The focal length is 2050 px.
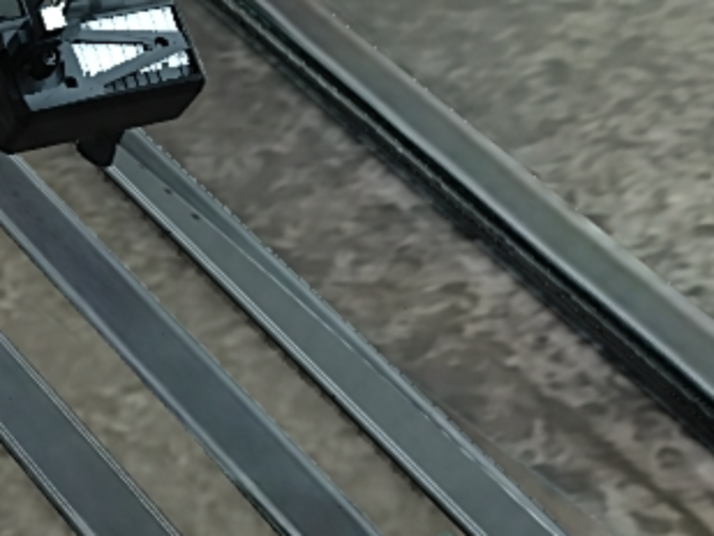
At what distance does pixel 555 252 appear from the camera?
919mm

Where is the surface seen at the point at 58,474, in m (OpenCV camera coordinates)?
(-0.115, 0.080, 0.785)

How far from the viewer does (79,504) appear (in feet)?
2.531

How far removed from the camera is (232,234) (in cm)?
93.7

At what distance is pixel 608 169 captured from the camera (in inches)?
40.27

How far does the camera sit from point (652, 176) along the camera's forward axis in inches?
40.20

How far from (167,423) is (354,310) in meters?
0.121

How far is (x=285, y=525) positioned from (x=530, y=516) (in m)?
0.095

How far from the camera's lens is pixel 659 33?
1.155m

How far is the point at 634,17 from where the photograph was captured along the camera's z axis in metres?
1.169

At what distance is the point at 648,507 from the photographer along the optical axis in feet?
2.644

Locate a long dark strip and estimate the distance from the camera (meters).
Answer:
(497, 236), 0.949 meters

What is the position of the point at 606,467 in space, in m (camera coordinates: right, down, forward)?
(0.100, 0.080, 0.824)

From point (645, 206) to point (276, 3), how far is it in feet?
0.785
